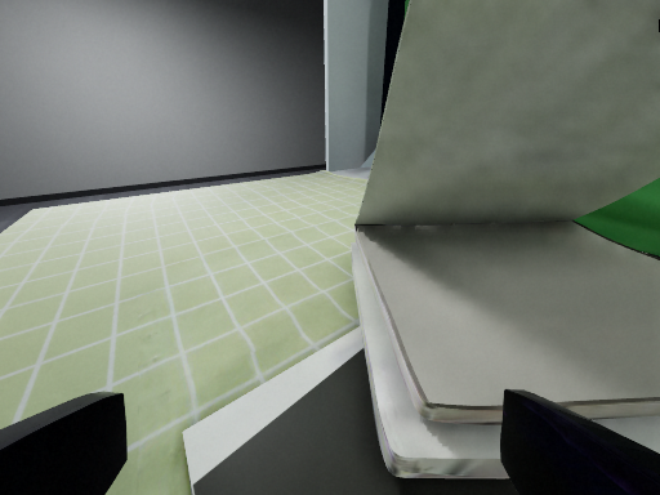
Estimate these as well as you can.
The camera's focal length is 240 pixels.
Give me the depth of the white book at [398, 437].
9.6 centimetres
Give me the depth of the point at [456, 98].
13.1 centimetres
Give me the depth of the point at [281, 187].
58.3 centimetres
